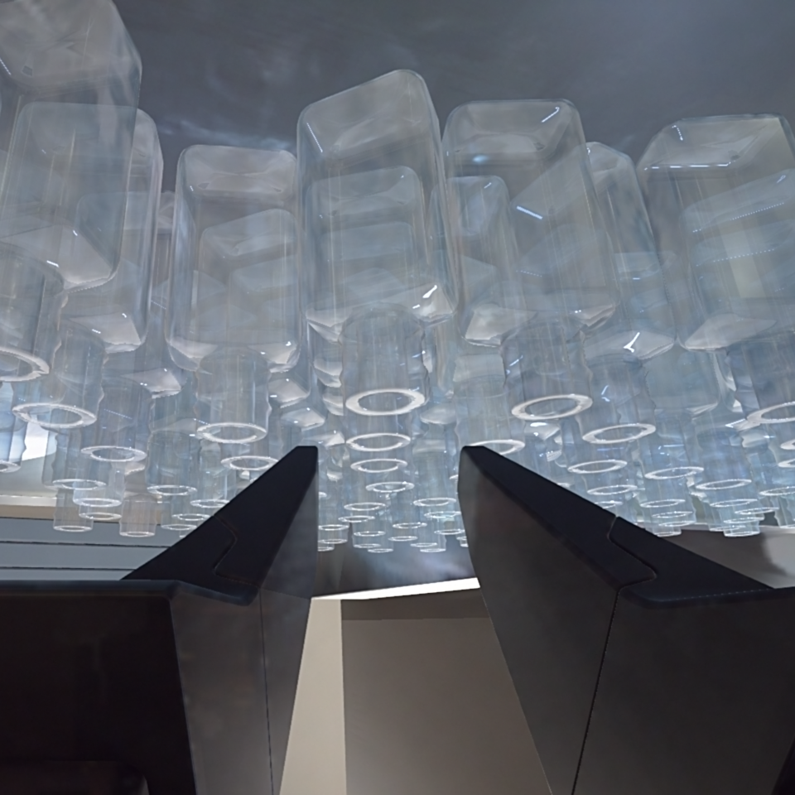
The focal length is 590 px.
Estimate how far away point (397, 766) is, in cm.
166.3
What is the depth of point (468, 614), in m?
1.418
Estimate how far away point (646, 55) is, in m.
0.142
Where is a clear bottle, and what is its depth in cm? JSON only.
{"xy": [384, 260], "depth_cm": 12.6}
